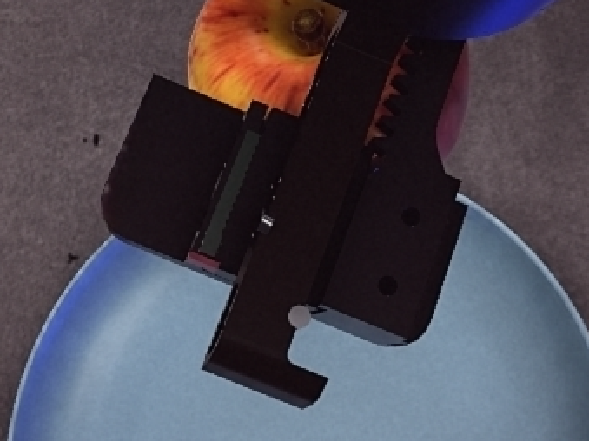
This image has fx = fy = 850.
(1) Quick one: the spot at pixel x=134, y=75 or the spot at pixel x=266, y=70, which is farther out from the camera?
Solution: The spot at pixel x=134, y=75
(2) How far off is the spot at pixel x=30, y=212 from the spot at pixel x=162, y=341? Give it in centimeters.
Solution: Approx. 8.9 centimetres
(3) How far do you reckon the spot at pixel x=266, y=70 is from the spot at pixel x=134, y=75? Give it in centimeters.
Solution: Approx. 18.0 centimetres
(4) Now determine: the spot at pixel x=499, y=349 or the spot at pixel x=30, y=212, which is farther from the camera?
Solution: The spot at pixel x=30, y=212
